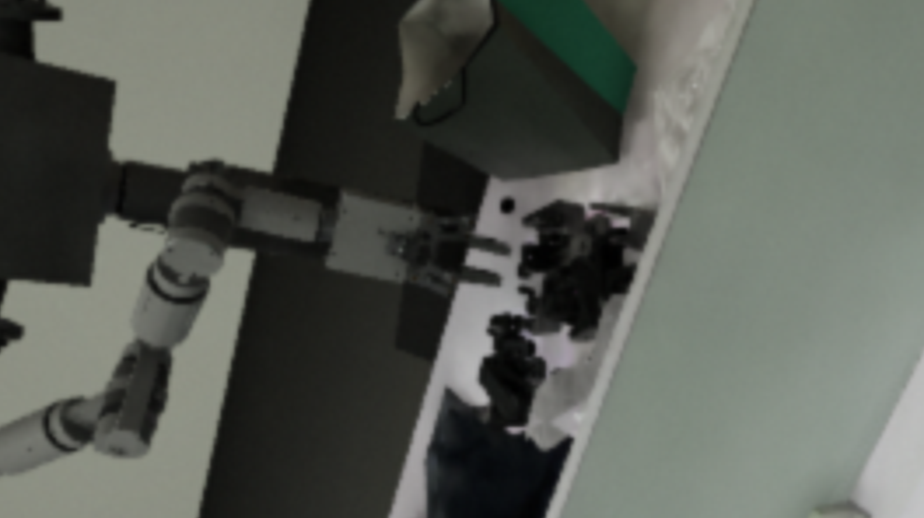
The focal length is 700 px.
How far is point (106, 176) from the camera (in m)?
1.093
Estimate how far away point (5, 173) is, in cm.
100.7
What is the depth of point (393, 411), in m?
2.704
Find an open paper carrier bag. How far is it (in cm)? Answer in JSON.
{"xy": [526, 124], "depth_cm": 73.4}
